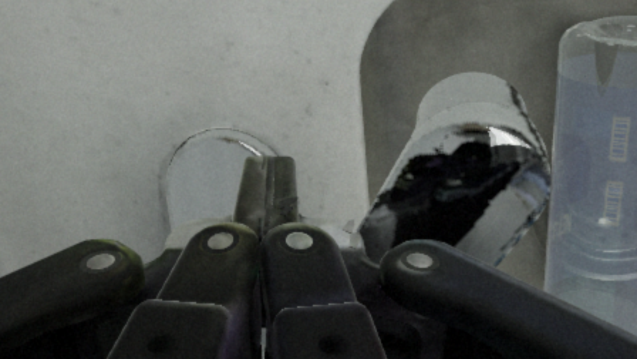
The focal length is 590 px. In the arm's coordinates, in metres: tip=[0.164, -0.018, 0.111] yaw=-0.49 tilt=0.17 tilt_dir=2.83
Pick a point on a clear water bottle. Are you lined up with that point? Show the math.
Clear water bottle: at (595, 197)
Going straight down, the gripper lands at: (324, 63)
Offset right in the picture ≈ 0.148 m
Offset up in the picture ≈ -0.095 m
Picture right, in the arm's axes = (cos(yaw), sin(yaw)) = (cos(-0.49), sin(-0.49)) = (0.882, -0.471)
Picture up, in the arm's axes = (-sin(yaw), cos(yaw)) = (0.471, 0.882)
Move = offset right × picture right + offset up × picture up = 0.148 × (0.882, -0.471) + (-0.095) × (0.471, 0.882) = (0.086, -0.153) m
Target = tip + move = (0.164, -0.018) + (0.086, -0.153) = (0.250, -0.171) m
Distance to move = √(0.086² + (-0.153)²) = 0.176 m
Lined up (within 0.02 m)? 0.176 ≥ 0.02, so no
